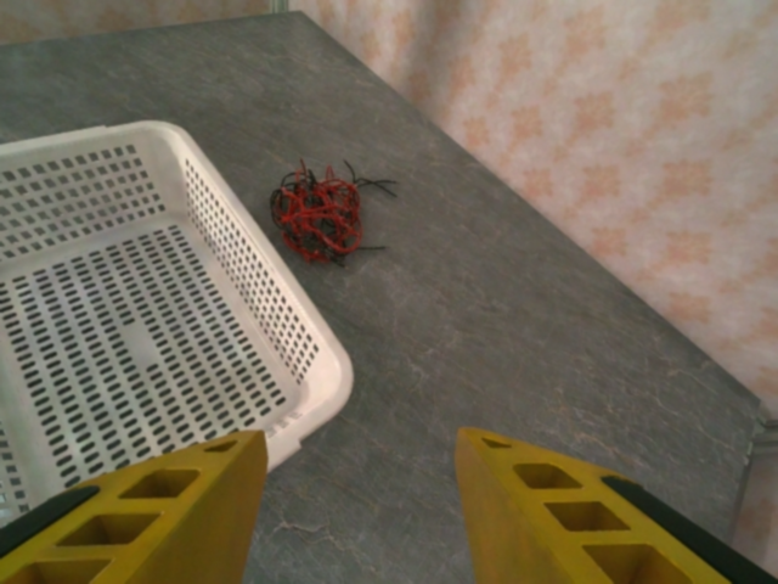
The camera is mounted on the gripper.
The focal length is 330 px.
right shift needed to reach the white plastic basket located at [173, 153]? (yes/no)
No

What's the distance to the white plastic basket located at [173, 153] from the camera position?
Around 352 millimeters.

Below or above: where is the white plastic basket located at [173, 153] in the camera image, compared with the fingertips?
In the camera image, the white plastic basket located at [173, 153] is above the fingertips.

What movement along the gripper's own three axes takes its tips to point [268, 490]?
Approximately 94 millimeters to the left, 193 millimeters down and 142 millimeters forward.

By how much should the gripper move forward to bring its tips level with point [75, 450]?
About 144 millimeters, forward only.

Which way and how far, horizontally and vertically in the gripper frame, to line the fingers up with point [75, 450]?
The sideways and vertical offset from the gripper's axis to point [75, 450] is 244 millimeters to the left and 144 millimeters down.

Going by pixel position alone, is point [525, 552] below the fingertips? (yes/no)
Yes.

